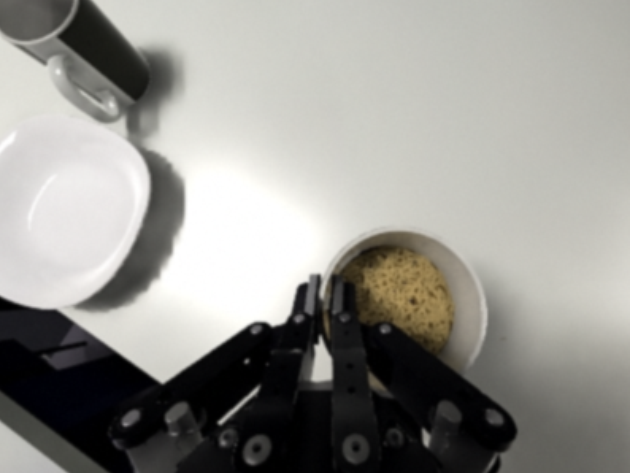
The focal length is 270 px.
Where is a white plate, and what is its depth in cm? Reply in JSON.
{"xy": [8, 223], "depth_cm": 32.0}
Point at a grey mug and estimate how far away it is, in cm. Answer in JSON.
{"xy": [59, 30], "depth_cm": 25.4}
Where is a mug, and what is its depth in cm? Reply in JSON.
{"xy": [459, 361], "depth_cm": 14.3}
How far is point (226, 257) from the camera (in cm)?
31.8
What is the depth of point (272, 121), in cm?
33.8
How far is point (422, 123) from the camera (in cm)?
32.8
